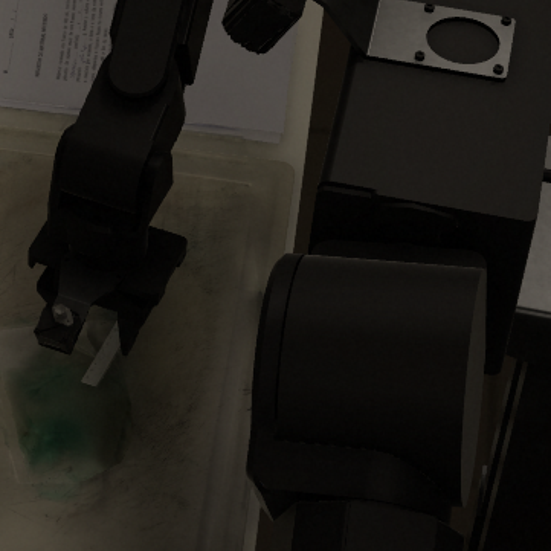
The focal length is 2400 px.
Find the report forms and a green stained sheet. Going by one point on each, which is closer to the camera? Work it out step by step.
Report forms: pixel (32, 107), depth ≈ 204.8 cm
Green stained sheet: pixel (99, 426), depth ≈ 178.6 cm
Comparison: 178.6 < 204.8
Closer to the camera: green stained sheet
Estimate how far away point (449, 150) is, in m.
1.247
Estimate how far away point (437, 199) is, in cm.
122.0
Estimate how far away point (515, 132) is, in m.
1.258
